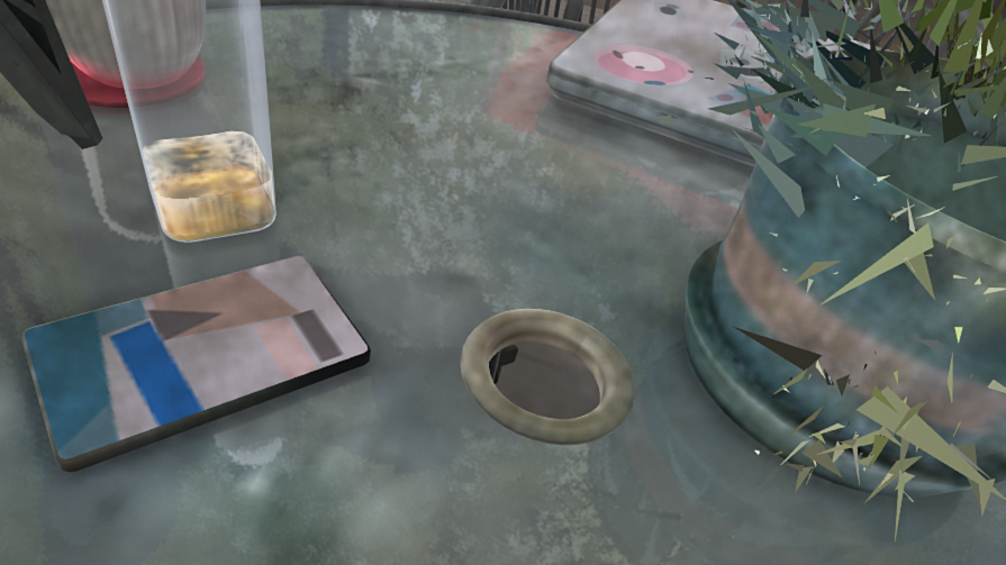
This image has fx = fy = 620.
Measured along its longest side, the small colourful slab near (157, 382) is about 10.7 centimeters.
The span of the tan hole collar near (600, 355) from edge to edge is 6.9 centimeters.
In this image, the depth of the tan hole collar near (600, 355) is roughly 25.2 centimeters.
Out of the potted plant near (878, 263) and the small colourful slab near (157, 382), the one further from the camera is the small colourful slab.
